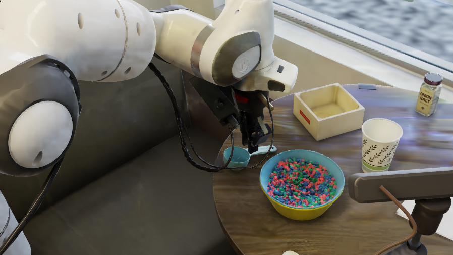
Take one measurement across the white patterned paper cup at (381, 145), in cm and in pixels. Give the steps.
Physical size ≈ 7.5 cm
Edge pixels: (362, 145), (397, 145)
Apparent size = 397 - 362 = 35 px
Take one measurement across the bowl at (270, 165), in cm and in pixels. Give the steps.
Physical size ≈ 17.5 cm
Edge pixels: (259, 179), (344, 179)
Apparent size = 344 - 259 = 85 px
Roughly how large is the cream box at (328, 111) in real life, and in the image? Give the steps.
Physical size ≈ 16.1 cm
Edge pixels: (298, 119), (360, 103)
Apparent size = sqrt((360 - 298)^2 + (119 - 103)^2) = 64 px
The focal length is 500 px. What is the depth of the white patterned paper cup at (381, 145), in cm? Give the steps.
Distance from the camera = focal length * physical size / apparent size = 500 * 7.5 / 35 = 107.1 cm
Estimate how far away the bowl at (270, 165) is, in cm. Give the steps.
Distance from the camera = focal length * physical size / apparent size = 500 * 17.5 / 85 = 102.9 cm
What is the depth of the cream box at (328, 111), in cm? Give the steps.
Distance from the camera = focal length * physical size / apparent size = 500 * 16.1 / 64 = 125.8 cm
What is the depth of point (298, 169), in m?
1.092
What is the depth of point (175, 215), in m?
1.885
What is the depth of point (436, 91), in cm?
127.1
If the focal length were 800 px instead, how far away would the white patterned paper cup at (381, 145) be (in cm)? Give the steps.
Distance from the camera = focal length * physical size / apparent size = 800 * 7.5 / 35 = 171.4 cm
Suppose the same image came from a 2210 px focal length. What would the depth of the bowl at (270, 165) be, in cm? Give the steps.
Distance from the camera = focal length * physical size / apparent size = 2210 * 17.5 / 85 = 455.0 cm
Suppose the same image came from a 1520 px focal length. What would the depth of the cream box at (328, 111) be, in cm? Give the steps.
Distance from the camera = focal length * physical size / apparent size = 1520 * 16.1 / 64 = 382.4 cm
